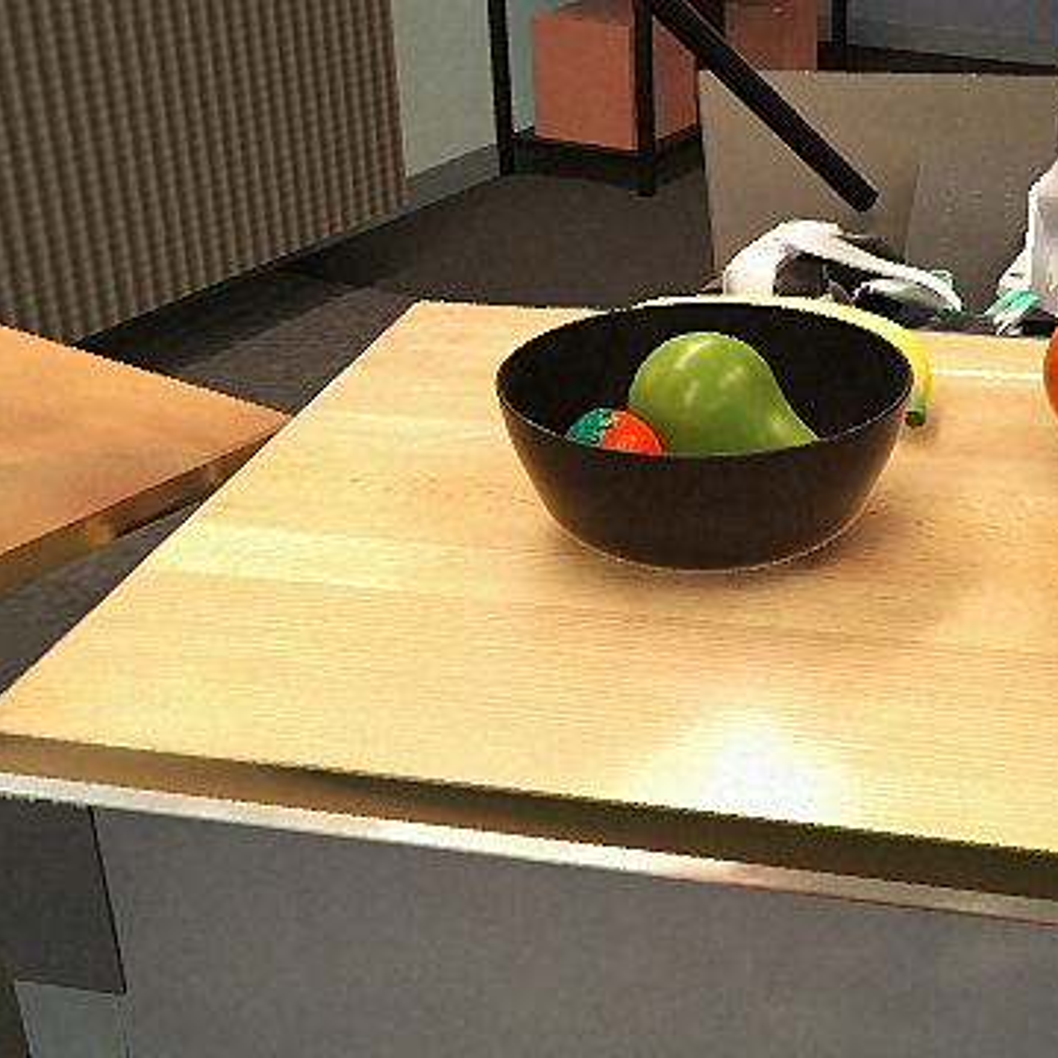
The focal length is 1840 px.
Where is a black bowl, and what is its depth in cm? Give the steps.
Position in the image: (830, 474)
Edges: (509, 437), (898, 437)
Size in pixels = 898 - 509 = 389 px
True size ~ 15.2 cm
Distance = focal length * true size / size in pixels = 1840 * 15.2 / 389 = 71.9 cm
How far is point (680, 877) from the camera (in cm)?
59.4
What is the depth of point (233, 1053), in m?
0.678
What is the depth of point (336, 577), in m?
0.741
